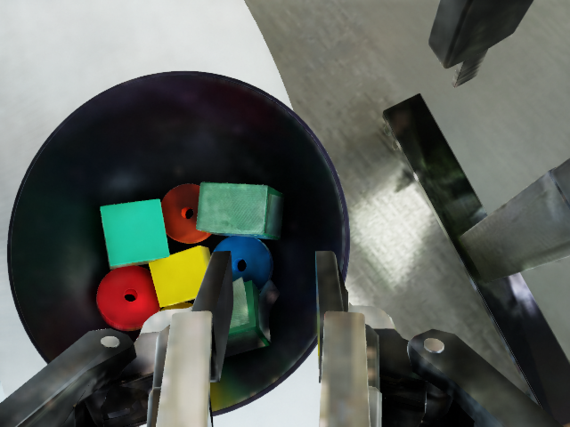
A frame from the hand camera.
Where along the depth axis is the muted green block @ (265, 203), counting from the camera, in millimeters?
291 millimeters
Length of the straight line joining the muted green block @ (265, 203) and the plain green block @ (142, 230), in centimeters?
7.3 centimeters
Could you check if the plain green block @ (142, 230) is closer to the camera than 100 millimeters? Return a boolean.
False
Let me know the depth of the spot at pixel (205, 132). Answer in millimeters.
323 millimeters
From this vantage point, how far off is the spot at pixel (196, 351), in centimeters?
12.1 centimeters
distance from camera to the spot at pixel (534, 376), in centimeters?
89.9 centimeters
